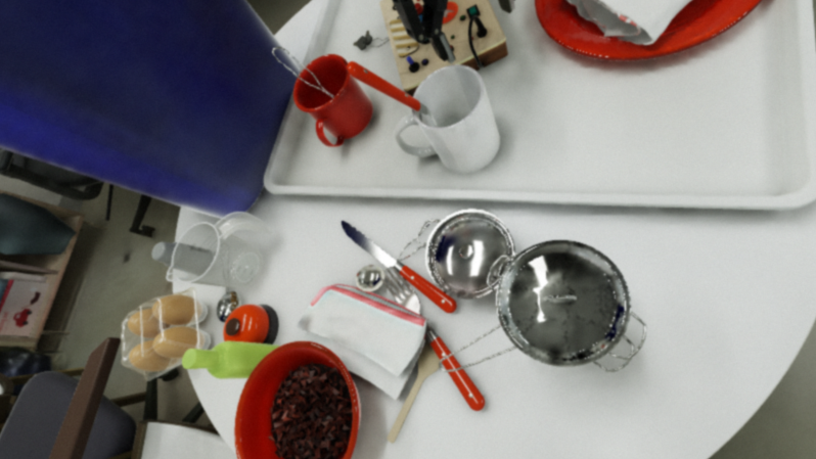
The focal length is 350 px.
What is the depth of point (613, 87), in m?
0.409
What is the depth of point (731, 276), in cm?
32.2
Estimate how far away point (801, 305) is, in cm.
30.0
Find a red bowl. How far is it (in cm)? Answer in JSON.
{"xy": [304, 428], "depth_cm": 39.1}
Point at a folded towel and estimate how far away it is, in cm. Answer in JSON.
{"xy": [351, 323], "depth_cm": 40.9}
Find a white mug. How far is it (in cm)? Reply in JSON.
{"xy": [453, 148], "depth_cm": 39.0}
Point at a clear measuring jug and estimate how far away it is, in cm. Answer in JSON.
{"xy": [200, 246], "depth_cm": 50.0}
